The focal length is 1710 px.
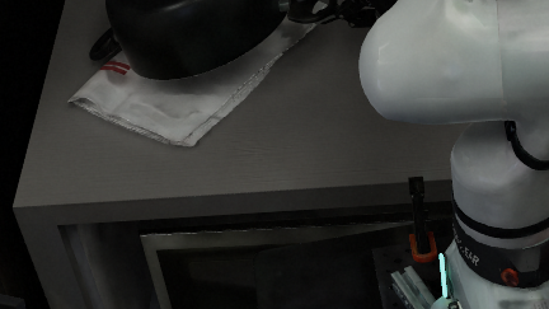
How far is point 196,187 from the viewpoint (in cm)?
220.0

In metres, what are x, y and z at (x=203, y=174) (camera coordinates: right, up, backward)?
(-0.092, -0.026, -2.215)

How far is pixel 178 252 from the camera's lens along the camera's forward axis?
233.1cm

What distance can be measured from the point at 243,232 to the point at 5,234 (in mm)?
355

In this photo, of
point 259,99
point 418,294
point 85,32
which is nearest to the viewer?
point 418,294

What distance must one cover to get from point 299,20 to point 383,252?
17.78 inches

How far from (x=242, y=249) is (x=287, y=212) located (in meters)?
0.082

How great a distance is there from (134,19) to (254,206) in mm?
295

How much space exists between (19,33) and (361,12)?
0.560 m

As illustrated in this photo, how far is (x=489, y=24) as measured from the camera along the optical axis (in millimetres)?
1508

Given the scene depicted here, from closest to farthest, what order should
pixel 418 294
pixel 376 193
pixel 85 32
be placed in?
pixel 418 294
pixel 376 193
pixel 85 32

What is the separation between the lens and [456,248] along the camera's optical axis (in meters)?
1.713

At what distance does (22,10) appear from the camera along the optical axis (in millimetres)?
2557

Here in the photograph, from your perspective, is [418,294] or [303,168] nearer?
[418,294]

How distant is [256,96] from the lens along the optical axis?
7.584ft

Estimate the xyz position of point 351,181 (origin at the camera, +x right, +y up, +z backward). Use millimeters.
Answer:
(97, -34, -2163)

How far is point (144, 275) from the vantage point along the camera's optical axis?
262.6 cm

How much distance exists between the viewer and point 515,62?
4.910 feet

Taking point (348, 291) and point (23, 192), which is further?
point (23, 192)

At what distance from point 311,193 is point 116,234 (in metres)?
0.419

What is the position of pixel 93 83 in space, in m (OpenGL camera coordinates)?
(-0.251, 0.099, -2.360)

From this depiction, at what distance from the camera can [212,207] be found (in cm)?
220.2
